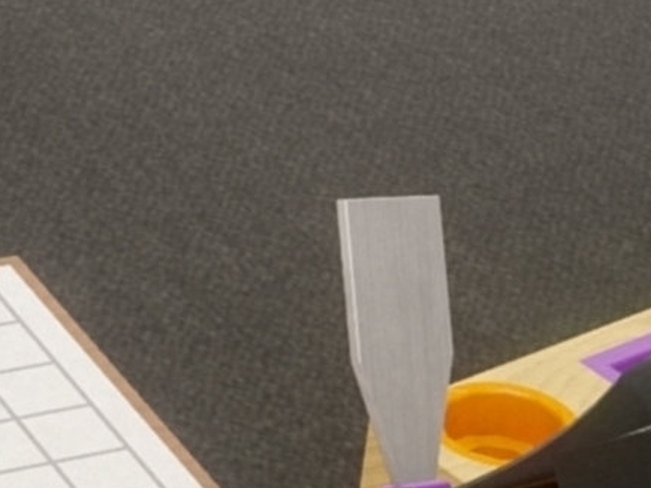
| closer to camera (the surface at (376, 403) vs the surface at (325, 377)) | the surface at (376, 403) |
| closest to lens, the spreader at (406, 368) or the surface at (108, 193) | the spreader at (406, 368) |
| true distance the surface at (60, 138) to the spreader at (406, 368) | 442 millimeters |
| the surface at (114, 259) z distance from camera | 1152 millimeters |
